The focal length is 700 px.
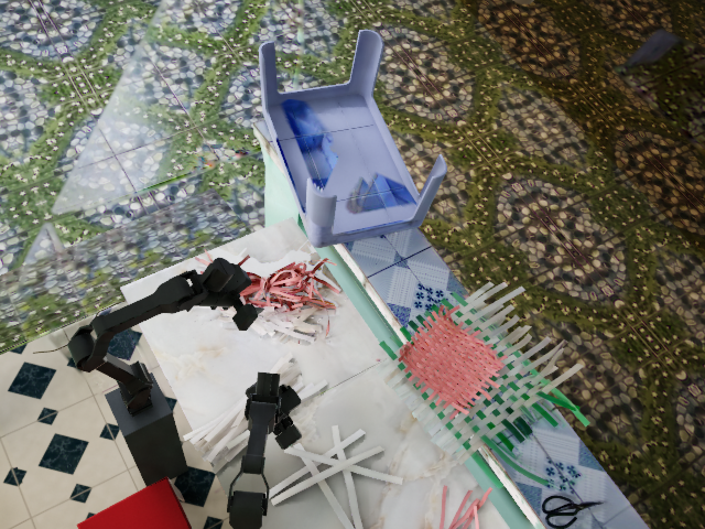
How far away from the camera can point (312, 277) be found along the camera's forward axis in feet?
7.230

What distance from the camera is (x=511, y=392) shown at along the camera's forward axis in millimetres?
1936

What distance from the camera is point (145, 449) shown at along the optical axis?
6.639 feet

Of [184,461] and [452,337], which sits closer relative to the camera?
[452,337]

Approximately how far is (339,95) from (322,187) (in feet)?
1.397

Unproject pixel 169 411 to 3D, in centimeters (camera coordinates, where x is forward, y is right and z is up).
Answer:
(193.8, -50.7, -40.7)

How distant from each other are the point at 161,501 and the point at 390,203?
3.712 feet

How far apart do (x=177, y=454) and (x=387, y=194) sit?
105.3 cm

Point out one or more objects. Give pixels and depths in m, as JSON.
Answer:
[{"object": "greyish-white strip offcuts", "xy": [281, 338], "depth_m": 2.094}, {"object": "black scissors", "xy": [578, 508], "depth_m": 1.785}, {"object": "blue plastic furniture", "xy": [347, 164], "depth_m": 2.313}, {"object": "pink woven panel", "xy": [438, 327], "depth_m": 2.007}]

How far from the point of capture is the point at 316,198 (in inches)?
75.04

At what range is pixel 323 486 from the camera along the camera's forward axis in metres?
1.858

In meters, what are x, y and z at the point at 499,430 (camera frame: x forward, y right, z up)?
(1.879, 0.395, -0.445)

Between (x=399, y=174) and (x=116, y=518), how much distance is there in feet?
4.428

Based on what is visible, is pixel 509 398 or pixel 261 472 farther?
pixel 509 398

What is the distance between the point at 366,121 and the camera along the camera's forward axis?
2.430 meters

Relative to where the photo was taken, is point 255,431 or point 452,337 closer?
point 255,431

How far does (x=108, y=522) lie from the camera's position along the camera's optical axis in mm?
1973

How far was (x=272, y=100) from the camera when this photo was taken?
239.3 cm
